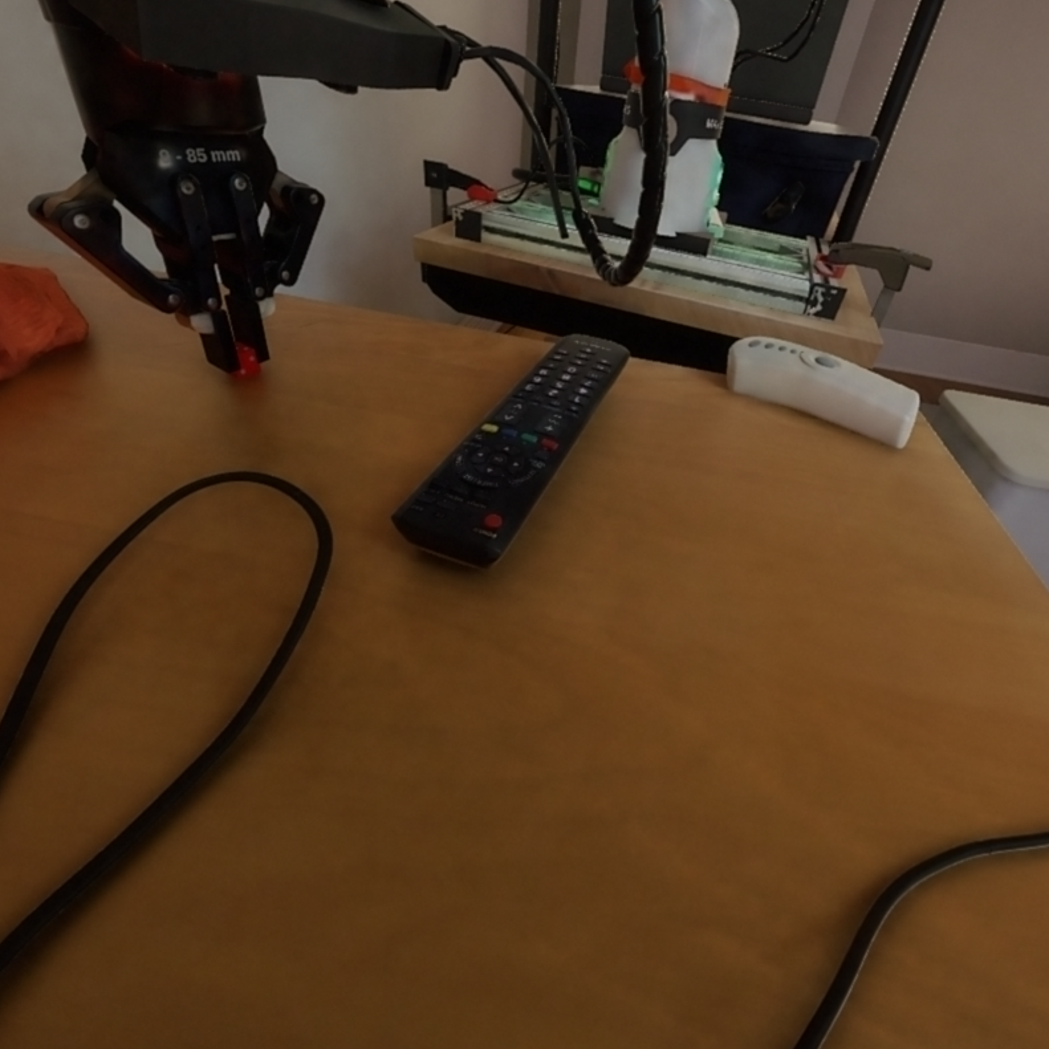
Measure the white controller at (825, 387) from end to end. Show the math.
Physical size ≈ 12.8 cm
Edge pixels: (729, 355), (914, 418)
Size in pixels = √((914 - 729)² + (418 - 355)²) = 195 px
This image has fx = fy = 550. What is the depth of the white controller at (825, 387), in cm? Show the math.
Depth = focal length × physical size / size in pixels = 550 × 12.8 / 195 = 36.1 cm
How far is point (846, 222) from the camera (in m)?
0.948
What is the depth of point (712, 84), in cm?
61.2
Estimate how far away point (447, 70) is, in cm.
26.5
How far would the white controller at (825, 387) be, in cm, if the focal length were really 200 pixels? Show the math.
Depth = focal length × physical size / size in pixels = 200 × 12.8 / 195 = 13.1 cm
